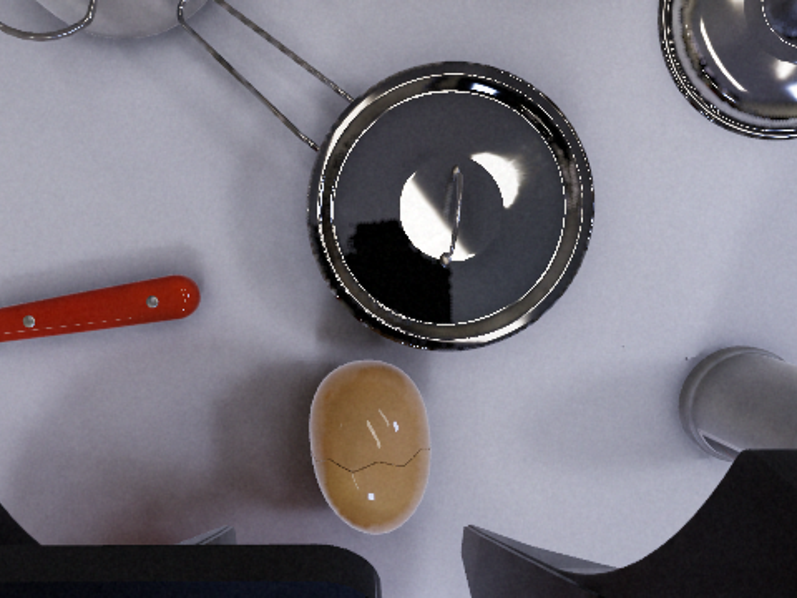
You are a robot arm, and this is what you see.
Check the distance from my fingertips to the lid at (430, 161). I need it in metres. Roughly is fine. About 0.12 metres straight-line.
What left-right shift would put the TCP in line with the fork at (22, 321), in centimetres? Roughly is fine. Around 13 centimetres to the left.
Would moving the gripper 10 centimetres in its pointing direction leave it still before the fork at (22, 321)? no
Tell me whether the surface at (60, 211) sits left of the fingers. yes
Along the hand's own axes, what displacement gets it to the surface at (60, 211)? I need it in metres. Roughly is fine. It's 0.12 metres to the left, 0.07 metres up and 0.10 metres forward.
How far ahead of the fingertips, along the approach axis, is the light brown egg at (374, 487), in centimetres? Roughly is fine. 2 centimetres from the fingertips.
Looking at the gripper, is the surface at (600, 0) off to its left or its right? Right, as far as I can tell.
